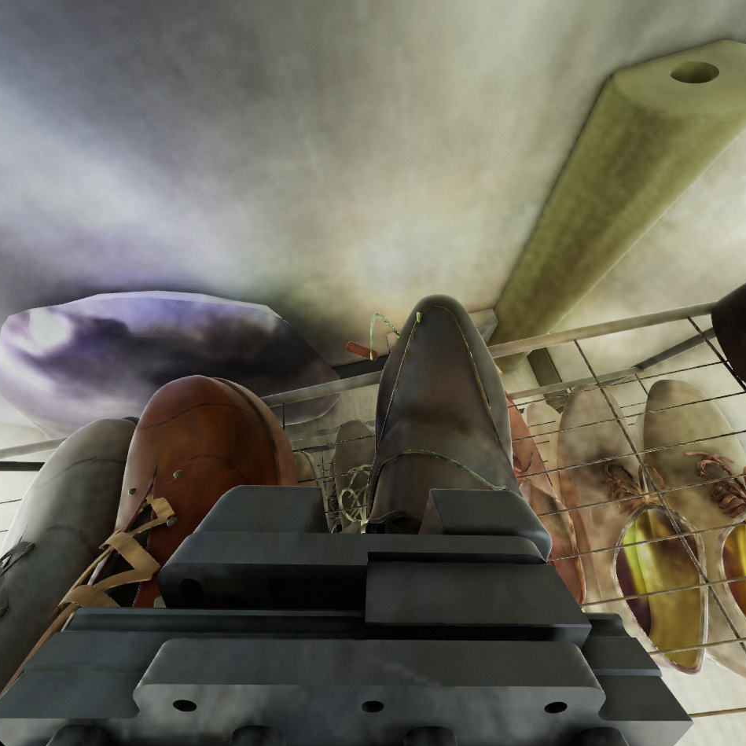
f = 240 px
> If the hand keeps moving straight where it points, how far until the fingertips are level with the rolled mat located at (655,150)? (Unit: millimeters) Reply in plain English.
The remaining forward travel before the fingers are even with the rolled mat located at (655,150) is 197 millimeters.
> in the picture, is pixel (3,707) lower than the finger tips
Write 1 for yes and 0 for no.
1.
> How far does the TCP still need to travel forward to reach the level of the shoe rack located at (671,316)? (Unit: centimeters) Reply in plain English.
Measured along the approach axis, the fingertips are short of the shoe rack located at (671,316) by 12.9 centimeters.
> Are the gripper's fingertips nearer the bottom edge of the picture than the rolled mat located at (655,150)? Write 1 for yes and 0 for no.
1.
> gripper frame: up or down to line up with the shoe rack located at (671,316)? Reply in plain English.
To aim directly at the shoe rack located at (671,316), the end effector must shift, in its own frame, up.
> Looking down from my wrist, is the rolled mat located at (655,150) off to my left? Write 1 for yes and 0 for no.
0
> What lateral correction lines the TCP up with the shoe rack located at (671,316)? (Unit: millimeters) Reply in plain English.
The left/right gap between the gripper fingers and the shoe rack located at (671,316) measures 285 millimeters right.
